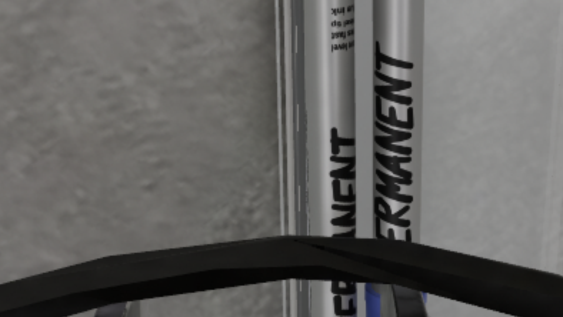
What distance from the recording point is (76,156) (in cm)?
25.3

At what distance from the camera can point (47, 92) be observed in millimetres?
246

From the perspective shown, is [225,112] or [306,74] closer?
[306,74]

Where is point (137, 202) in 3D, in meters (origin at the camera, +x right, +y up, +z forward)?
(-0.041, -0.012, 0.259)

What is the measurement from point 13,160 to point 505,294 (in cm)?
18.9

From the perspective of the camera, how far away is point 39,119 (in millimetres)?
249

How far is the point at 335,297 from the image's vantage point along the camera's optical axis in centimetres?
24.6

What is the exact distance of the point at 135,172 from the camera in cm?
25.6

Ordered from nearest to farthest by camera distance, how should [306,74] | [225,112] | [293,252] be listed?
1. [293,252]
2. [306,74]
3. [225,112]

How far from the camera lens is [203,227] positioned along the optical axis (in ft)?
0.86

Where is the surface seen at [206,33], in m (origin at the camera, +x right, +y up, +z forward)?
(-0.020, 0.033, 0.242)

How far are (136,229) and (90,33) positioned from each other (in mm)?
58

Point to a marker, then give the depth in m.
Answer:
[397, 44], 0.223 m

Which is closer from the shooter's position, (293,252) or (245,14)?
(293,252)

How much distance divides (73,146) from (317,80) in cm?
7.3

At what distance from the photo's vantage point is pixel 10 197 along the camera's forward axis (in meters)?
0.26

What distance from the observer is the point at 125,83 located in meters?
0.25

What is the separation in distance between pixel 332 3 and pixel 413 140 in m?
0.04
